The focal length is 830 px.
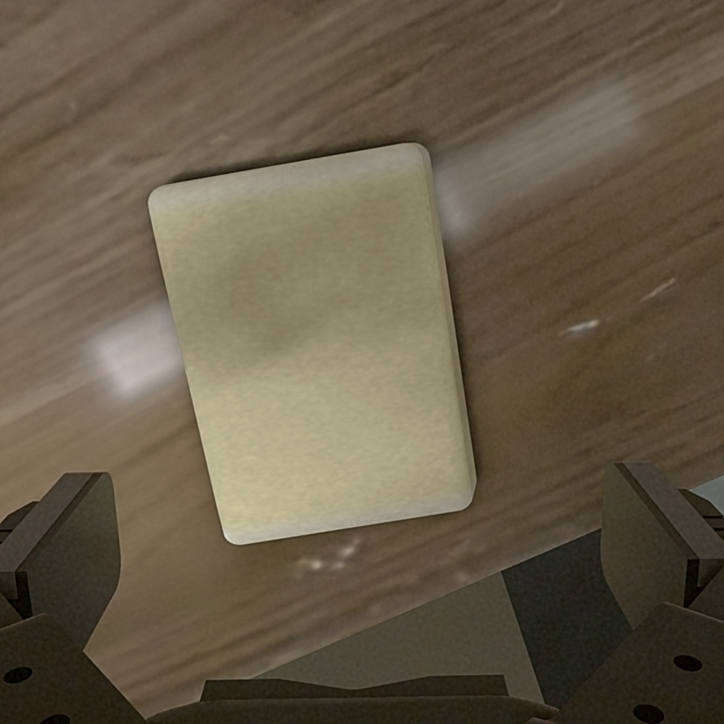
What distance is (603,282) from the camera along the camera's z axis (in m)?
0.24

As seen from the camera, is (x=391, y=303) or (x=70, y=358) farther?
(x=70, y=358)

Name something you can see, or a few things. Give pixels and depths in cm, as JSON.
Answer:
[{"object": "pale yellow sponge", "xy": [356, 320], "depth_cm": 22.1}]

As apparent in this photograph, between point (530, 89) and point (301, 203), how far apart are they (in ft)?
0.23

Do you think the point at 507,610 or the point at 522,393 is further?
the point at 507,610

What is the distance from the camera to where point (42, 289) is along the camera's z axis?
23.7 cm

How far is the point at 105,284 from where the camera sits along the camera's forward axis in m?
0.24

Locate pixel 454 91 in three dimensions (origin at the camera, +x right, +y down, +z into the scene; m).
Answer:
(0.025, -0.073, 0.224)

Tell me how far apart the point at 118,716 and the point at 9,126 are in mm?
196

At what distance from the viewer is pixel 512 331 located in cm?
24.1

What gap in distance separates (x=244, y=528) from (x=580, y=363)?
0.354ft

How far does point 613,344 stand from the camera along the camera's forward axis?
0.793 ft

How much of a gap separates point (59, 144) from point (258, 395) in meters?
0.09

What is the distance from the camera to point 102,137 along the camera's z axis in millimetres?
227

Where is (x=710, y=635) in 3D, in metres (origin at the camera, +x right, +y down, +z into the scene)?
(0.034, 0.026, 0.081)

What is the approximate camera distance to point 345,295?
219 millimetres

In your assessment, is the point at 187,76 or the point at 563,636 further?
the point at 563,636

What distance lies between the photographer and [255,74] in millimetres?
223
